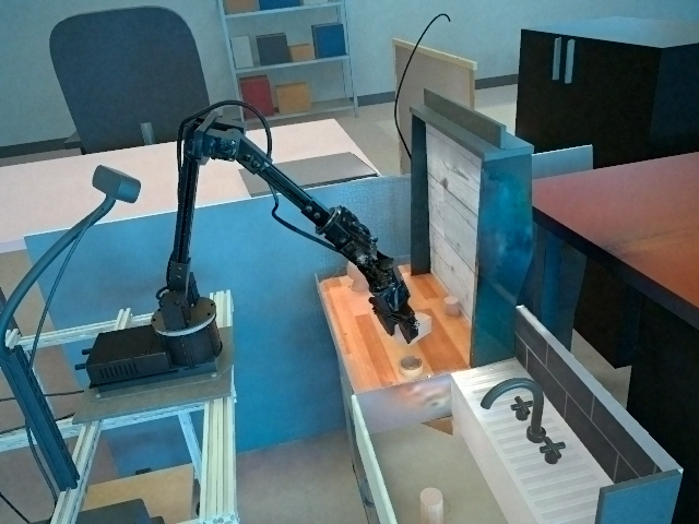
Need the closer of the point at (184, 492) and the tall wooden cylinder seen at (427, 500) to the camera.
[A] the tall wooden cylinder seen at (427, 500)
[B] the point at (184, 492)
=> A
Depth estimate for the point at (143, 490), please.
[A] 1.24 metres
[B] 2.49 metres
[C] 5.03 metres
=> A
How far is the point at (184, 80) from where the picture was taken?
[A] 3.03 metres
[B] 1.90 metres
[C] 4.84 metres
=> B
